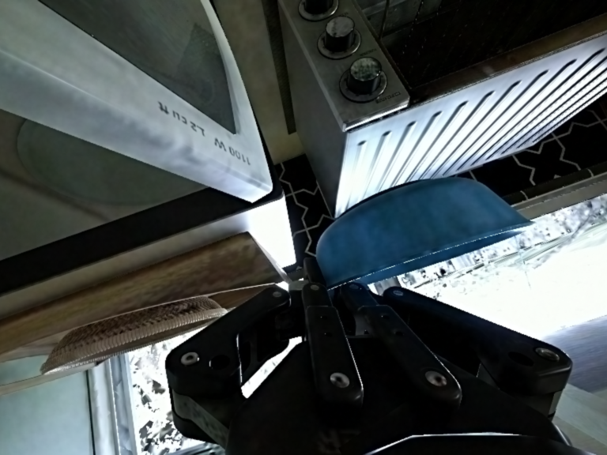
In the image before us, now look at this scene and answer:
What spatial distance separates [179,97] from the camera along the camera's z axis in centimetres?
14.0

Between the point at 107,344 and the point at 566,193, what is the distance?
3.331ft

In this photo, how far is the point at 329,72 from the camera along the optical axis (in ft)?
0.92

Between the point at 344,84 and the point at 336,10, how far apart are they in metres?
0.10

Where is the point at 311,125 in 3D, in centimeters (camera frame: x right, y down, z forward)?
(0.8, -16.1, 42.3)

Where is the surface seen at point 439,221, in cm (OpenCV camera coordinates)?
(5.5, -0.2, 11.8)

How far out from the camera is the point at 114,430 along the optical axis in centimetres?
63.8

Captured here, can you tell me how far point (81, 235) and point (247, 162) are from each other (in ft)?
0.59

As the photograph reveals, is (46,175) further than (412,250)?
Yes

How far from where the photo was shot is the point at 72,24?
0.304ft

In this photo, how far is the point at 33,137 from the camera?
1.063 ft

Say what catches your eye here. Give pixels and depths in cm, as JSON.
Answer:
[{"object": "blue bowl", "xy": [442, 217], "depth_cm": 11.8}]

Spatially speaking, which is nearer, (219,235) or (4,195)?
(219,235)

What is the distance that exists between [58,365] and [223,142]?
317 mm

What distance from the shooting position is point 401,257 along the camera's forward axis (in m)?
0.11

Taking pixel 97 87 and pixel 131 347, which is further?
pixel 131 347

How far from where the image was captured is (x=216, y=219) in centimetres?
23.4

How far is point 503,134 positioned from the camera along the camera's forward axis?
1.481 ft
